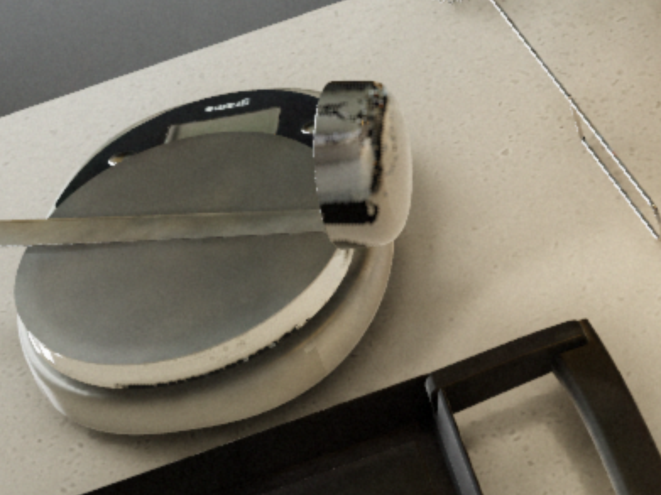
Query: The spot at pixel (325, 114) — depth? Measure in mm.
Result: 743 millimetres.
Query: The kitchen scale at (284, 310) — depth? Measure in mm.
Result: 767 millimetres.
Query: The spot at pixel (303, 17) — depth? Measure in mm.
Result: 996 millimetres.
